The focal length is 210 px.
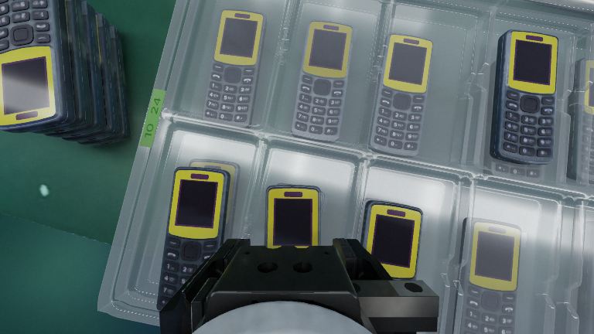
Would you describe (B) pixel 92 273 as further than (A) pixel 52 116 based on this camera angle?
Yes

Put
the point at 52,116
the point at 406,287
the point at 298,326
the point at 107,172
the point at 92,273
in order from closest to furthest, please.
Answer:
the point at 298,326, the point at 406,287, the point at 52,116, the point at 107,172, the point at 92,273

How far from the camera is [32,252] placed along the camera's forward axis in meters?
0.934

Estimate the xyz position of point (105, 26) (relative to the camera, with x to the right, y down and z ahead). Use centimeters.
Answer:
(-18.7, -13.7, 20.2)

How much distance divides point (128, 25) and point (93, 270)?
3.890ft

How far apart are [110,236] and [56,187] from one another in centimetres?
7.6

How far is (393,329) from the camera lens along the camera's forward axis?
0.064m

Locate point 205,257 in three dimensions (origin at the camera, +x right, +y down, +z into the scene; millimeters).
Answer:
(-76, 75, 171)

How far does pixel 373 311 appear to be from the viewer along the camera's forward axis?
6.3 centimetres

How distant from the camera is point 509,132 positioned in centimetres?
18.0

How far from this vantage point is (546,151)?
178mm

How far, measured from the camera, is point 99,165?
211 millimetres

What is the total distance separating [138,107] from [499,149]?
0.348 meters

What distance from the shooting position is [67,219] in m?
0.206

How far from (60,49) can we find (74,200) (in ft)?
0.461

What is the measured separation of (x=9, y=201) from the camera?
0.208 metres

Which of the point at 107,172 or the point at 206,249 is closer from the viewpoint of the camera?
the point at 206,249
